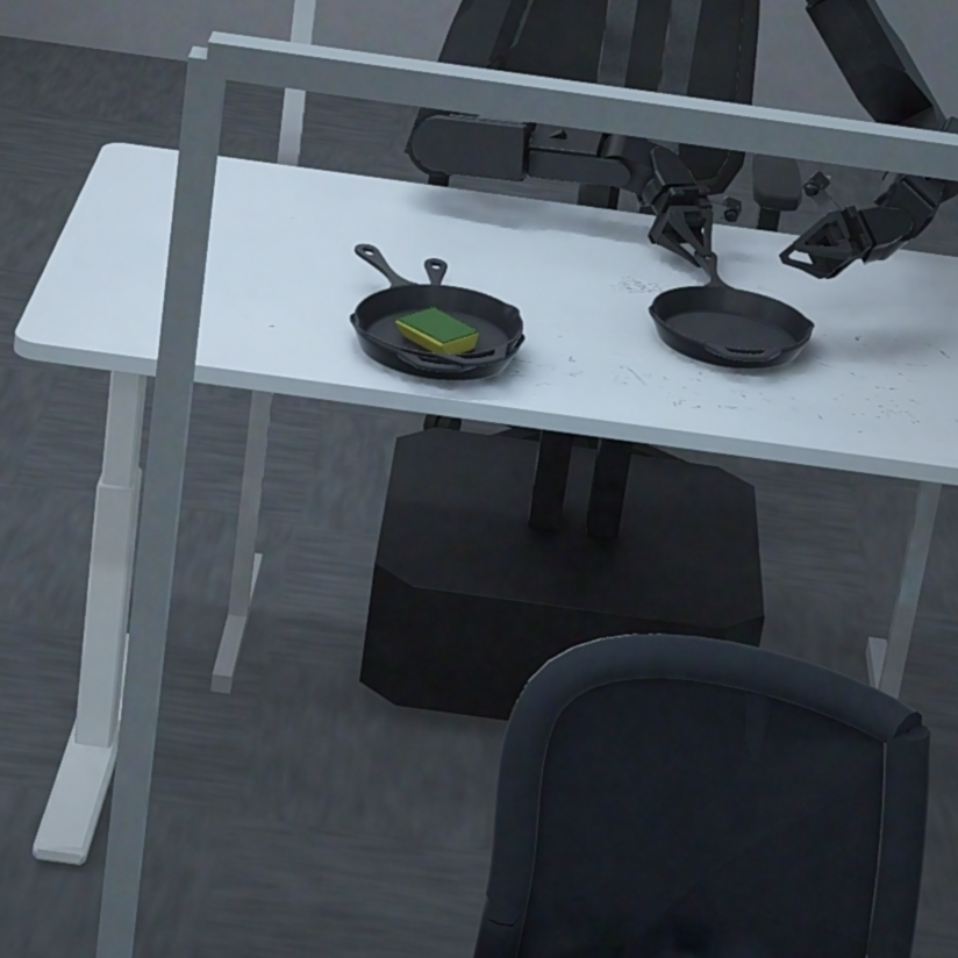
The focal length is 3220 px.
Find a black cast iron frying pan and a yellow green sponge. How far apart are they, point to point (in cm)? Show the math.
Black cast iron frying pan: at (727, 324), depth ≈ 445.9 cm
Yellow green sponge: at (450, 330), depth ≈ 420.5 cm
Offset in the image plane ≈ 38.0 cm
Depth offset = 445.9 − 420.5 = 25.4 cm
Total distance = √(offset in the image plane² + depth offset²) = √(38.0² + 25.4²) = 45.7 cm
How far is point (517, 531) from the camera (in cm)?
511.0
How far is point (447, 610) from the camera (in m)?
4.90
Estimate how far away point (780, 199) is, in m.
5.47
